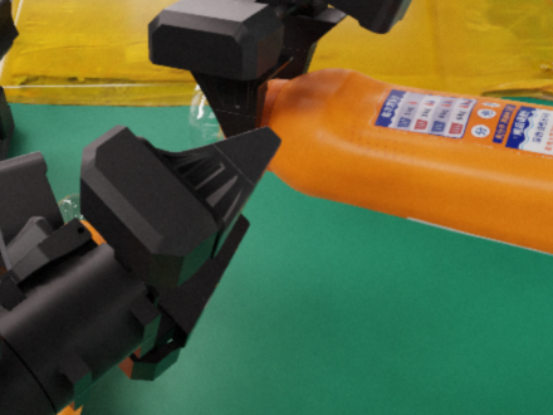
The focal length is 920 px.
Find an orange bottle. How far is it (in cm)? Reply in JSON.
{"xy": [494, 162], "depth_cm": 47.8}
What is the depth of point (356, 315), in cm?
74.1
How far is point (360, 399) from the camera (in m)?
0.697
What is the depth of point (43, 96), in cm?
88.8
